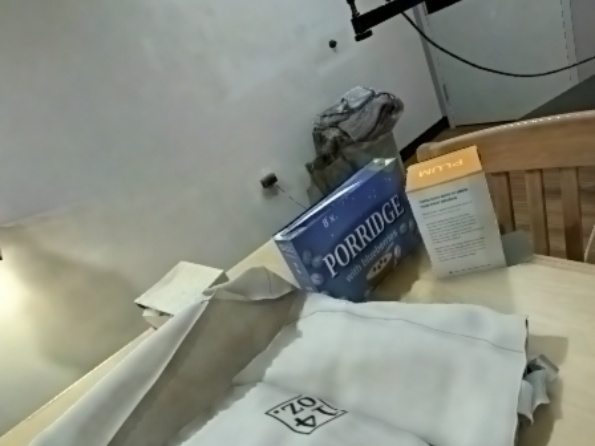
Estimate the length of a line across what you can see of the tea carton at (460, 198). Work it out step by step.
Actual span ≈ 14.9 cm
Opposite edges: (444, 154), (486, 270)
Span in the image = √((486 - 444)² + (270 - 154)²) = 123 px
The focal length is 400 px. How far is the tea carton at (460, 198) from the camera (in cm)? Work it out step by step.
Depth = focal length × actual span / span in the image = 400 × 14.9 / 123 = 48.5 cm
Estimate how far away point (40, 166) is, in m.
1.572
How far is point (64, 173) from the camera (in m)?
1.626
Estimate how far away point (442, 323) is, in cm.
36.8
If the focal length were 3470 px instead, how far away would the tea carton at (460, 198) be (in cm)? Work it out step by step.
Depth = focal length × actual span / span in the image = 3470 × 14.9 / 123 = 420.3 cm
